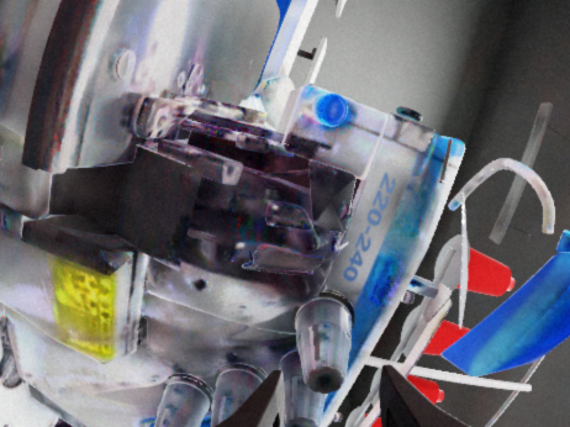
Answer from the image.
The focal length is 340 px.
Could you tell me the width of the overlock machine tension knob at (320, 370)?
The overlock machine tension knob at (320, 370): about 2.2 cm.
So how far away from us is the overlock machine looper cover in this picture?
That's 10.9 cm.
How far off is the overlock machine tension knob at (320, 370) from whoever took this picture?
Estimated at 10.8 cm.
